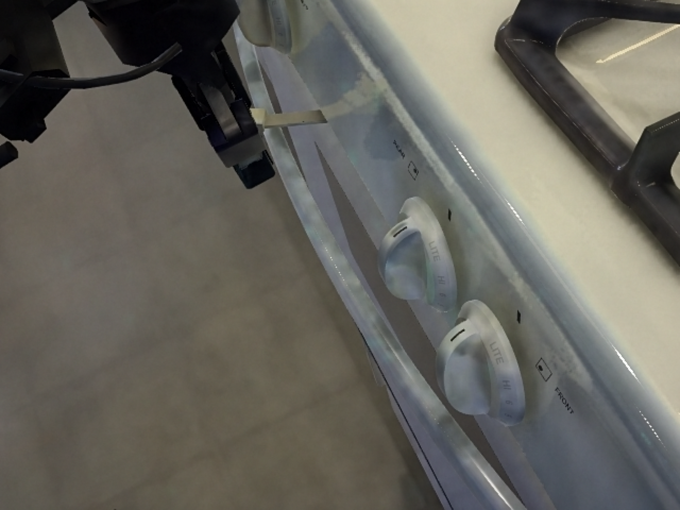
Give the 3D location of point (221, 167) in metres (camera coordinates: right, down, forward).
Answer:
(-0.200, -0.148, 1.963)

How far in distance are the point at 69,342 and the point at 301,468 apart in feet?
1.55

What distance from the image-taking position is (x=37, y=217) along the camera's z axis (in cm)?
200.4

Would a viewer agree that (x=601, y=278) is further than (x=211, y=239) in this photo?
No

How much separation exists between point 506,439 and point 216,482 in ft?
3.20

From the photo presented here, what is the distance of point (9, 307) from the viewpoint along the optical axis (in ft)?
6.16

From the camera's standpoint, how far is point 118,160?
204.6cm

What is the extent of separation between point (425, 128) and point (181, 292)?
128.2cm

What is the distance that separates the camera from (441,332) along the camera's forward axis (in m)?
0.69

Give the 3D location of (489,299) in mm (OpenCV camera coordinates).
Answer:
(69, 20, 534)

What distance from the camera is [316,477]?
151.6cm

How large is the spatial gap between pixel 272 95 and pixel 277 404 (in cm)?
66.1

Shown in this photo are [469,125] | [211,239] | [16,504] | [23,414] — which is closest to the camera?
[469,125]

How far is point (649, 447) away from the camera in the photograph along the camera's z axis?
1.355ft

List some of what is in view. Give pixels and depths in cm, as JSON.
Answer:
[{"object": "stove knob", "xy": [424, 262], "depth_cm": 56.4}, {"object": "burner grate", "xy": [646, 163], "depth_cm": 47.0}]

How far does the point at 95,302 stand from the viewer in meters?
1.83

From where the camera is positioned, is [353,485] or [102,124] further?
[102,124]

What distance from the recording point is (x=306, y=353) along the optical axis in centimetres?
165.5
